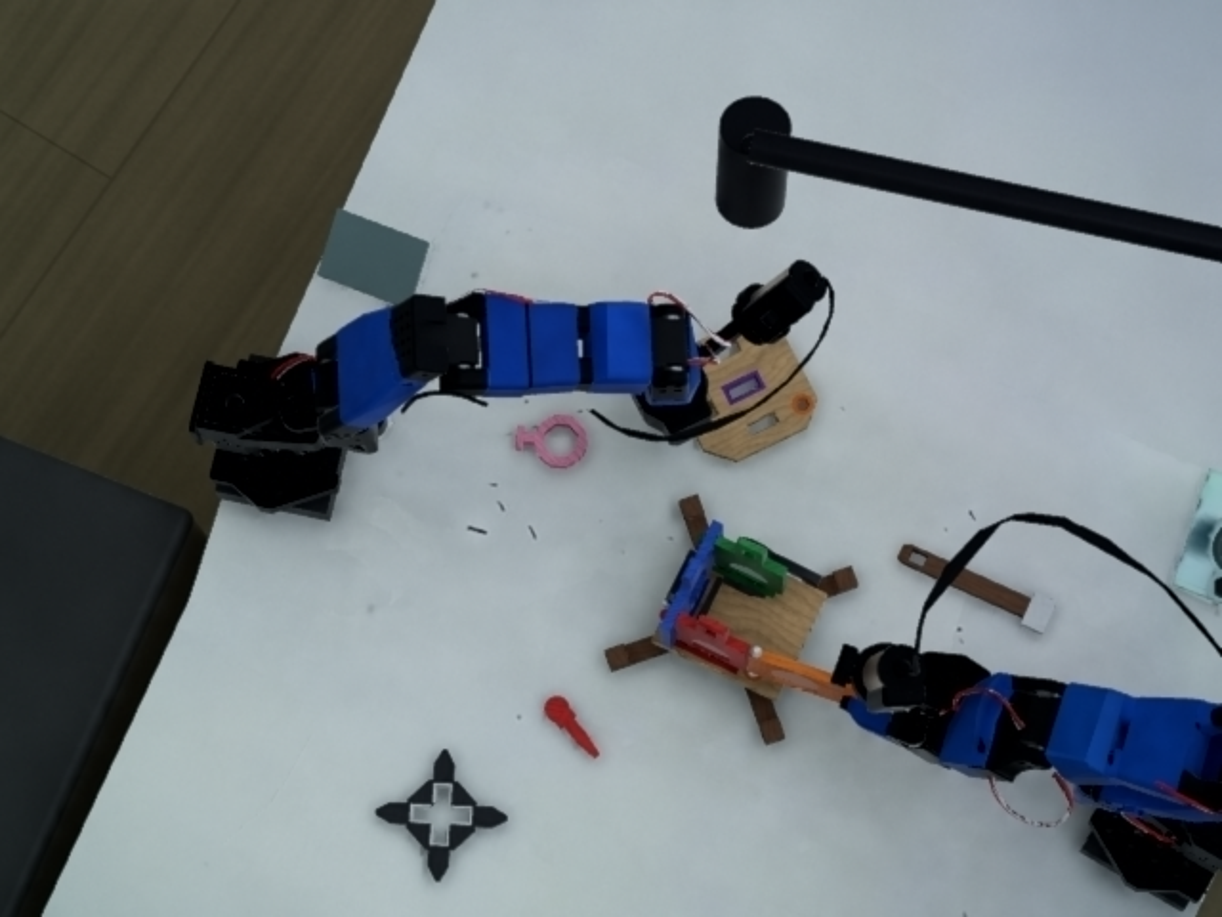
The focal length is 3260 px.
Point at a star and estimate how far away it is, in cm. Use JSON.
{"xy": [422, 801], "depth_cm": 216.5}
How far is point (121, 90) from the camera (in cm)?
309.6
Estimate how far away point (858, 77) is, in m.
2.295
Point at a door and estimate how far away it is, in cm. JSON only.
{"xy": [787, 673], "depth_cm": 213.0}
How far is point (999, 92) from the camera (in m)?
2.289
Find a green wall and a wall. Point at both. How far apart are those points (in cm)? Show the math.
Green wall: at (730, 553), depth: about 212.9 cm
Wall: at (701, 562), depth: about 212.5 cm
Difference in the image plane: about 2.0 cm
Depth difference = 212.9 - 212.5 = 0.4 cm
Total distance = sqrt(difference in the image plane^2 + depth difference^2) = sqrt(2.0^2 + 0.4^2) = 2.0 cm
